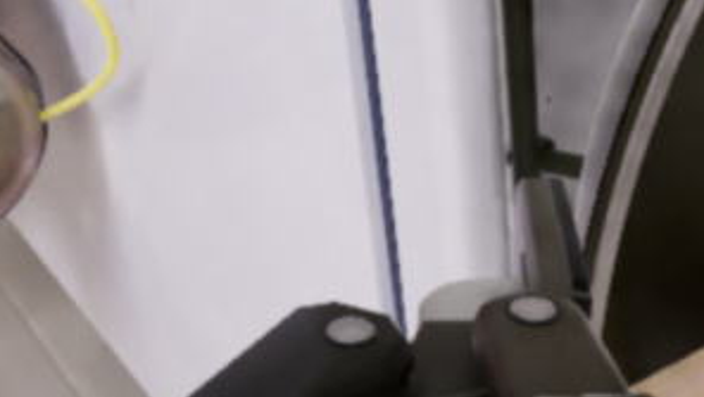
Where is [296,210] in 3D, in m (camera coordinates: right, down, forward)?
(-0.017, 0.003, 0.365)

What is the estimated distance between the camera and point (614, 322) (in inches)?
11.41

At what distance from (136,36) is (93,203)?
0.164 meters

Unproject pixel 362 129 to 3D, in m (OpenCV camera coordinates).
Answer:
(0.003, -0.018, 0.311)

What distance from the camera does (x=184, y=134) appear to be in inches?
16.87

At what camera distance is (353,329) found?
120 mm

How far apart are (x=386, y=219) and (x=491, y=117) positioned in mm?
50

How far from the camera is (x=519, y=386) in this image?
0.112 meters

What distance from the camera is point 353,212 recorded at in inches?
12.99

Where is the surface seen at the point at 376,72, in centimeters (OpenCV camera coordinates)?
(0.6, -3.1, 30.0)

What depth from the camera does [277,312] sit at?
413 mm

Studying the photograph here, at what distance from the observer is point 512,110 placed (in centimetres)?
29.4

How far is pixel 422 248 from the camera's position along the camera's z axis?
1.034ft

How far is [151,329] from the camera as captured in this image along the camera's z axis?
1.880ft

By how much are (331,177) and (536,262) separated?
0.638ft

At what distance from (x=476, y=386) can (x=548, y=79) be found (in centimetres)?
21.8

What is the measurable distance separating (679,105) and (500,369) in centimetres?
17.3
